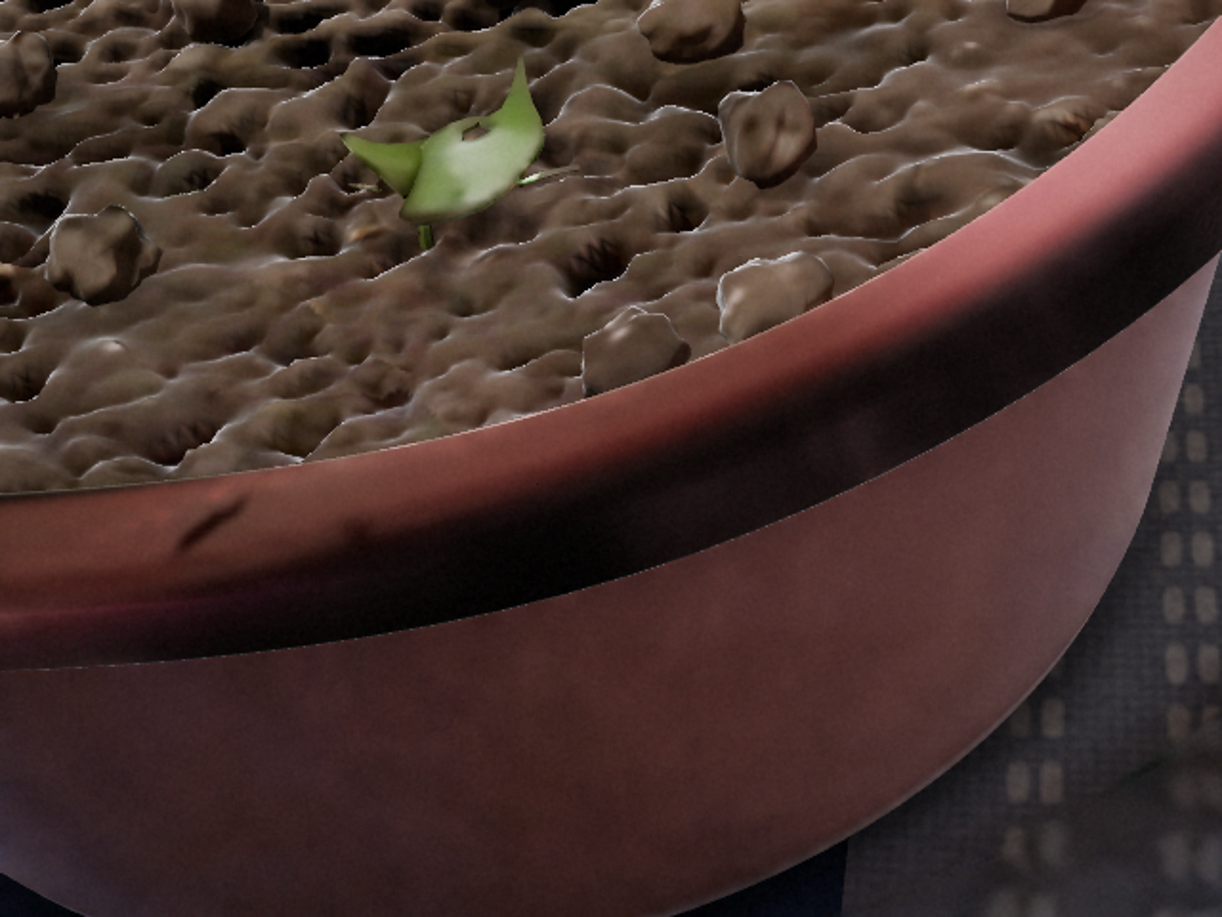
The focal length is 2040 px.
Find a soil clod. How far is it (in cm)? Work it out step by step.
Location: (83, 258)
Endpoints: (56, 290), (137, 221)
Size in the image = sqrt((137 - 56)^2 + (290 - 221)^2) = 106 px
Actual size ≈ 1.5 cm
Distance = focal length * actual size / size in the image = 2040 * 1.5 / 106 = 28.9 cm
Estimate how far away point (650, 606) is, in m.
0.225
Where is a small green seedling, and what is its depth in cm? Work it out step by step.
Location: (449, 186)
Endpoints: (391, 188), (538, 113)
Size in the image = sqrt((538 - 391)^2 + (188 - 113)^2) = 165 px
Actual size ≈ 2.5 cm
Distance = focal length * actual size / size in the image = 2040 * 2.5 / 165 = 30.9 cm
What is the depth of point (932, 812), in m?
0.303
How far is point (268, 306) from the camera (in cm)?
29.0
